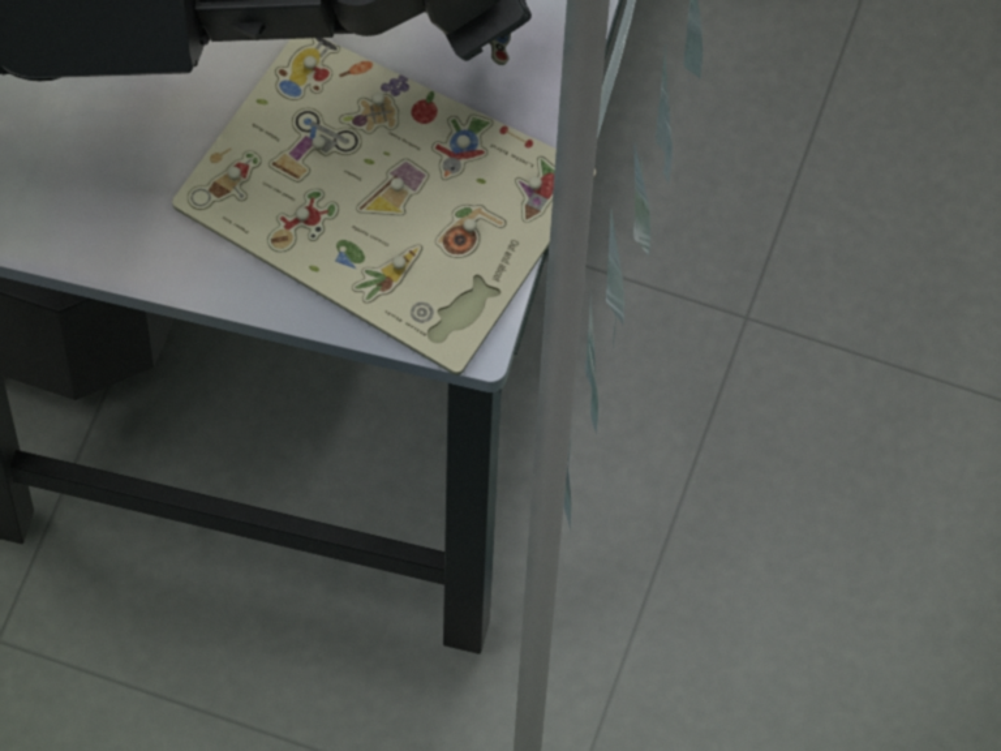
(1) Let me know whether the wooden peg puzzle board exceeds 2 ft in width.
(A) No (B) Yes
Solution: A
